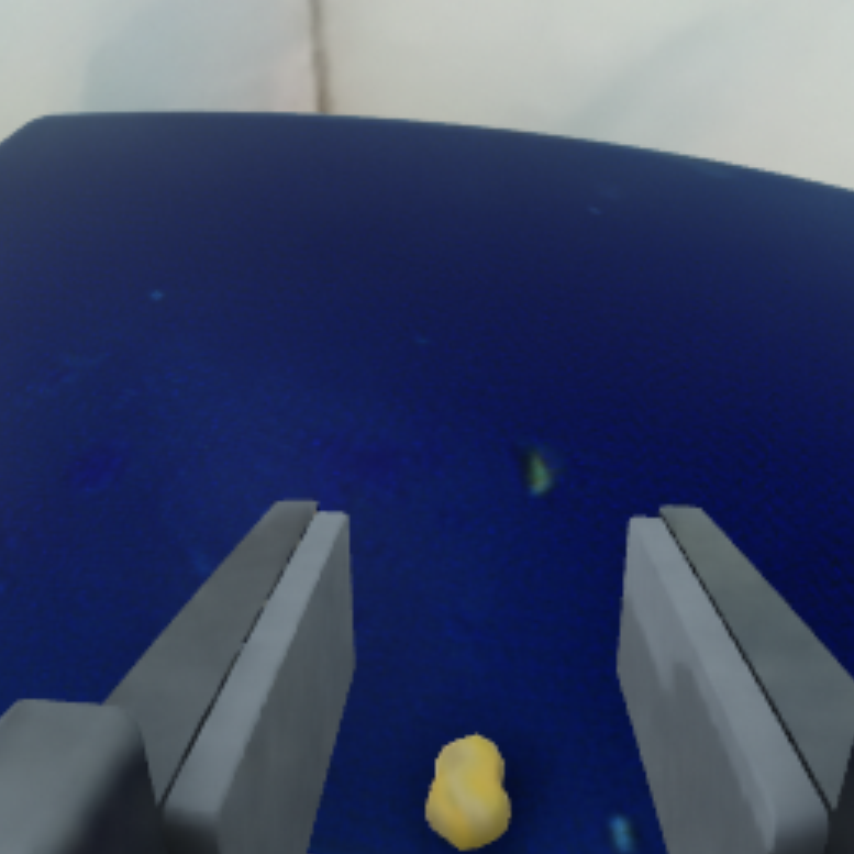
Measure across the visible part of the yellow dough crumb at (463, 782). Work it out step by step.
Actual size ≈ 1.4 cm
Endpoints: (458, 741), (473, 847)
Apparent size = √((473 - 458)² + (847 - 741)²) = 107 px
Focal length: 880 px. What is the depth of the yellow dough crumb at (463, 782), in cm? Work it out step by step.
Depth = focal length · actual size / apparent size = 880 · 1.4 / 107 = 11.5 cm
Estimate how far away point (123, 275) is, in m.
0.192
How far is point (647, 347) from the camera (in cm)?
17.5
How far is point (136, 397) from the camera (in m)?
0.163
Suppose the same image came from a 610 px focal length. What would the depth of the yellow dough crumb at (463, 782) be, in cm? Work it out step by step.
Depth = focal length · actual size / apparent size = 610 · 1.4 / 107 = 8.0 cm
